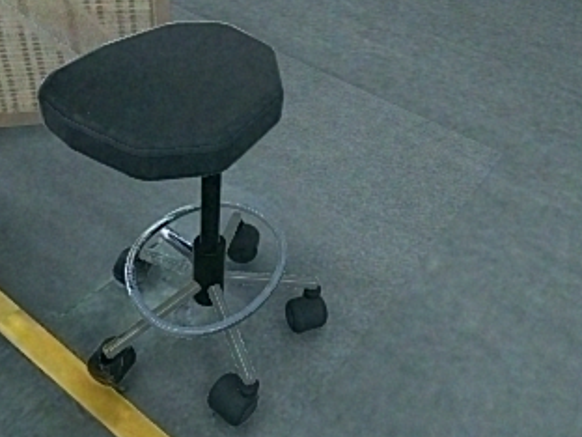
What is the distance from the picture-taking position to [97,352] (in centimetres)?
93.3

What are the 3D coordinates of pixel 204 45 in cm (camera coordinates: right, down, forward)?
(-12.3, -23.8, 77.4)

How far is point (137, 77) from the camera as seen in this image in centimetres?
70.1

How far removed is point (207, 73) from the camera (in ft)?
2.374

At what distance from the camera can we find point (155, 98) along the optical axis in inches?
26.53

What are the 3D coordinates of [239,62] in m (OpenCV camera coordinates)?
(-0.073, -0.210, 0.751)

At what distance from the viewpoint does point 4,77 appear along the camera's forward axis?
1.225 metres

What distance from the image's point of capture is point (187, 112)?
659 mm

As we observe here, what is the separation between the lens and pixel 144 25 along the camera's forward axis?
123.3 cm

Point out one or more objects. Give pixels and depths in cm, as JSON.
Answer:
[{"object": "stool", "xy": [146, 79], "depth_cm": 70.0}]

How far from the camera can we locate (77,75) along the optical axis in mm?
691
